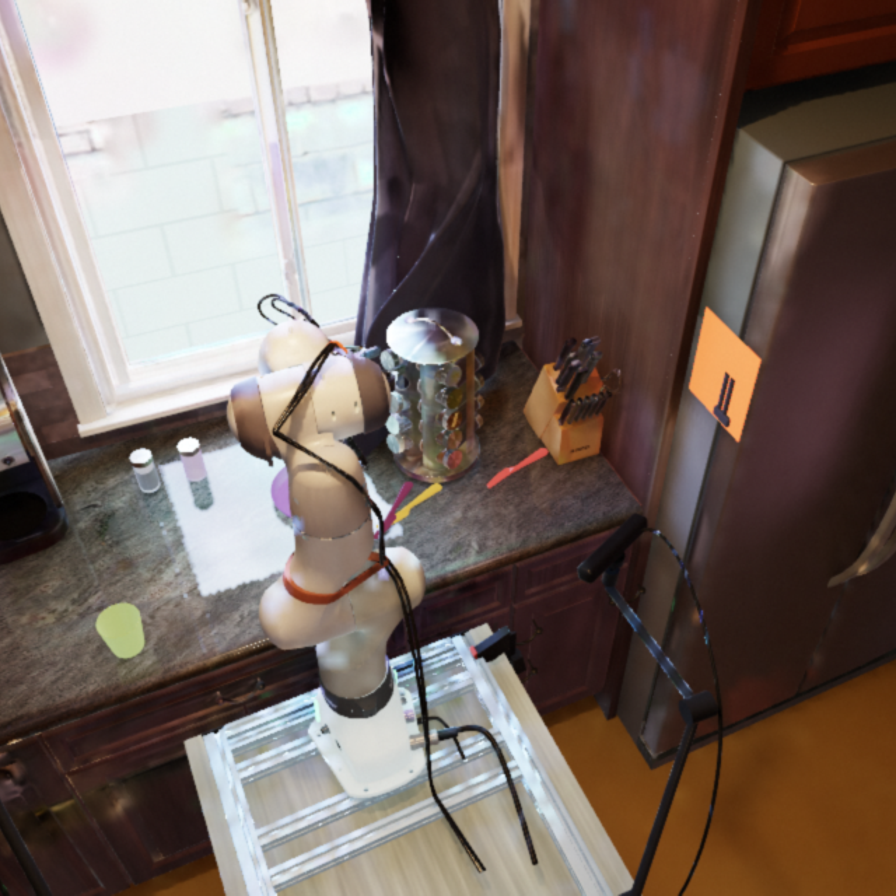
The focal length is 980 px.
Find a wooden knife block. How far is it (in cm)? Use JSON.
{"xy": [559, 415], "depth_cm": 209.5}
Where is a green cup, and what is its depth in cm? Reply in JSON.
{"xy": [128, 625], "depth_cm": 180.6}
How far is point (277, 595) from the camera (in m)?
1.42
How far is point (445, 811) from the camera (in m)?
1.59
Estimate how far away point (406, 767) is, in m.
1.64
